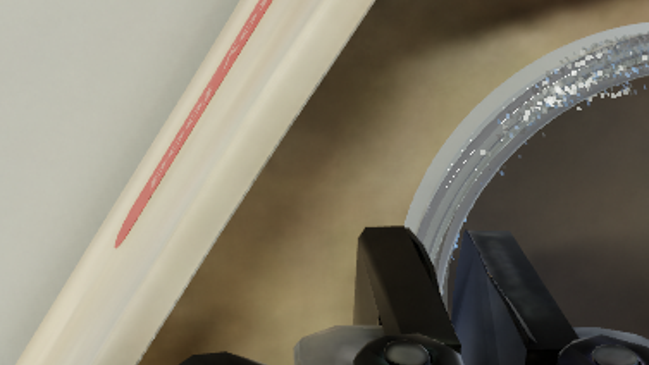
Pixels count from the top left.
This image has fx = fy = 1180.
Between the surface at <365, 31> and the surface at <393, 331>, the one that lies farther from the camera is the surface at <365, 31>.
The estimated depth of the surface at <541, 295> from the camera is 6 inches.
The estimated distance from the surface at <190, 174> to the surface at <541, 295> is 2 inches.
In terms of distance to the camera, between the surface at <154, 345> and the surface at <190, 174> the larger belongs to the surface at <154, 345>.
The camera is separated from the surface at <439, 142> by 8 inches.
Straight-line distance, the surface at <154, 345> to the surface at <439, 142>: 2 inches.
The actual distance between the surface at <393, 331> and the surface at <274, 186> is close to 2 inches.
